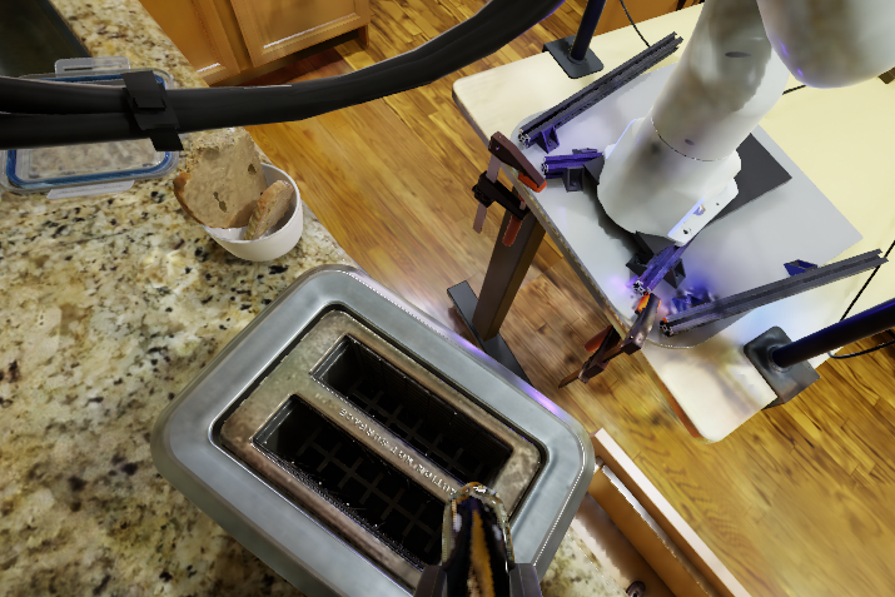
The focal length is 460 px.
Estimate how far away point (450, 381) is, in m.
0.329
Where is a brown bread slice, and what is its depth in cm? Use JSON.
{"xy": [268, 215], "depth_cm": 49.1}
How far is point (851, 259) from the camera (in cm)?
69.5
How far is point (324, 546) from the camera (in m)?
0.272
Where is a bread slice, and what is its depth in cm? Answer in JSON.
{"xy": [213, 175], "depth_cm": 46.5}
